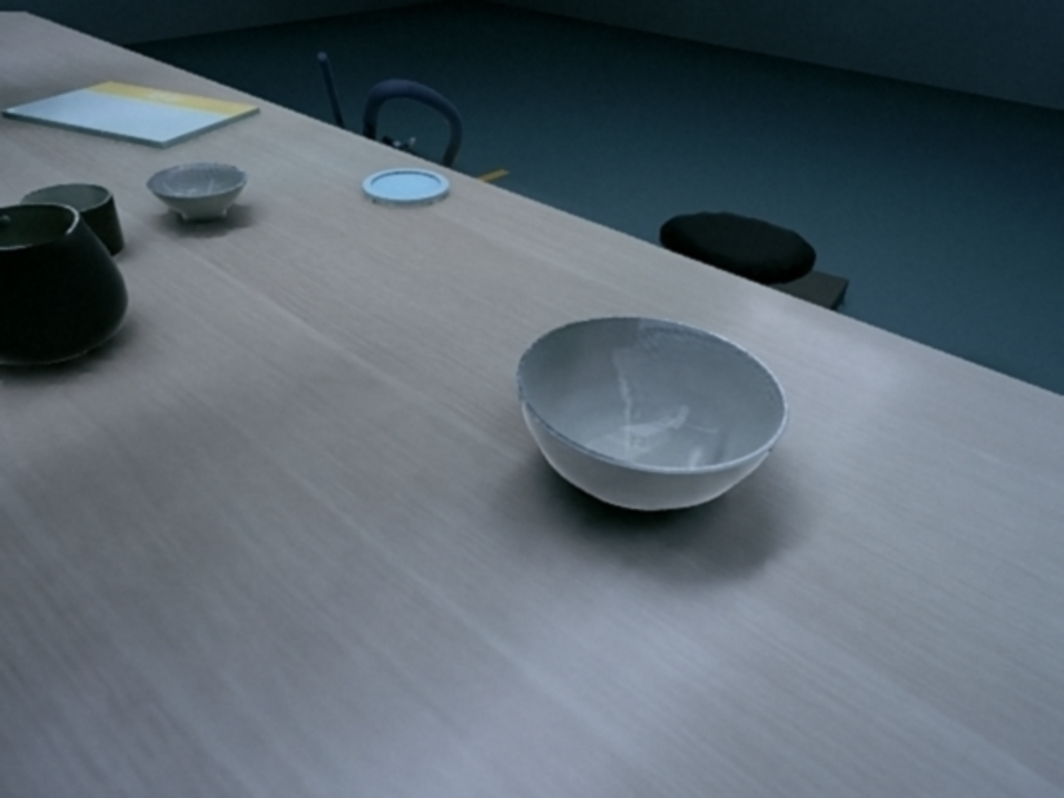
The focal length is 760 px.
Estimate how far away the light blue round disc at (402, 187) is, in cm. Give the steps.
Real size ≈ 7.7 cm
Opposite edges: (362, 187), (450, 187)
Apparent size = 450 - 362 = 88 px
Distance = focal length * real size / apparent size = 760 * 7.7 / 88 = 66.5 cm
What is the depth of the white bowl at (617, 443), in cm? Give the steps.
Real size ≈ 12.2 cm
Opposite edges: (524, 413), (789, 413)
Apparent size = 789 - 524 = 265 px
Distance = focal length * real size / apparent size = 760 * 12.2 / 265 = 35.0 cm
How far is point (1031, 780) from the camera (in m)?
0.260
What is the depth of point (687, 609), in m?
0.313
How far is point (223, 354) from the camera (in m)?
0.451
